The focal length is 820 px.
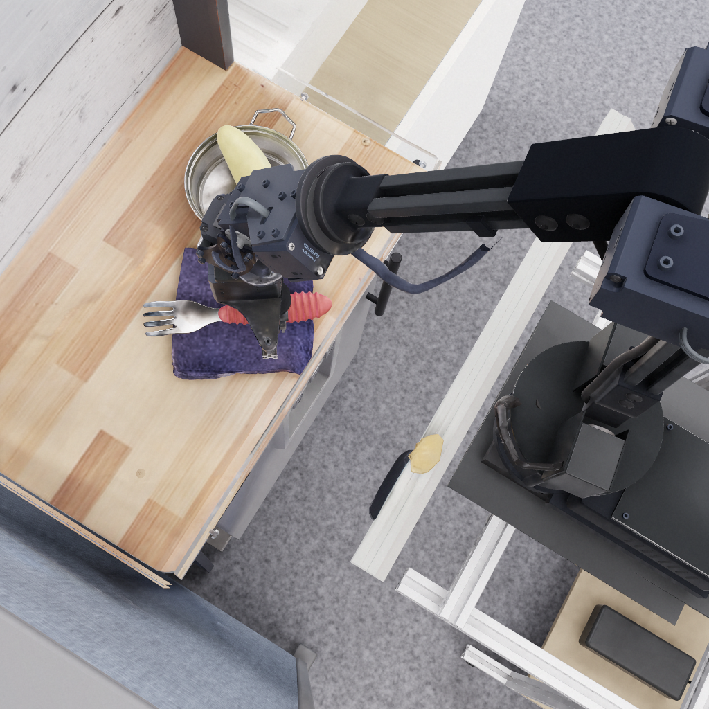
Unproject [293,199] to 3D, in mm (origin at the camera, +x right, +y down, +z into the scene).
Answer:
(-31, -78, 417)

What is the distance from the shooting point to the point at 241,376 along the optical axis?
0.649 m

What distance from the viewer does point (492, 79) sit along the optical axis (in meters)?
1.289

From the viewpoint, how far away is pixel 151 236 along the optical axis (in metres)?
0.676

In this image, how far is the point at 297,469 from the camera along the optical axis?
48.47 inches

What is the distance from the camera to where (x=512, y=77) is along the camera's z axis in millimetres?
1445

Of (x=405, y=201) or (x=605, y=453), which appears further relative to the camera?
(x=605, y=453)

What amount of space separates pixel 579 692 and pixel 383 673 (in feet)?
1.927

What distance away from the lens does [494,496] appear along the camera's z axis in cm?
63.3

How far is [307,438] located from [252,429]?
61.0cm

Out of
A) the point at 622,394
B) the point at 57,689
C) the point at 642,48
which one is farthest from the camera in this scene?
the point at 642,48

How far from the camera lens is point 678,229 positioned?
26.6cm

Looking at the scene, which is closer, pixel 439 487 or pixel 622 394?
pixel 622 394

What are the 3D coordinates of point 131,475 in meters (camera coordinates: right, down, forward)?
(-0.168, 0.091, 0.622)

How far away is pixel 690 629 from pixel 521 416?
2.442 feet

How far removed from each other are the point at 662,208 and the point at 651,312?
0.035 meters

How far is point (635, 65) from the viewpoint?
1470 millimetres

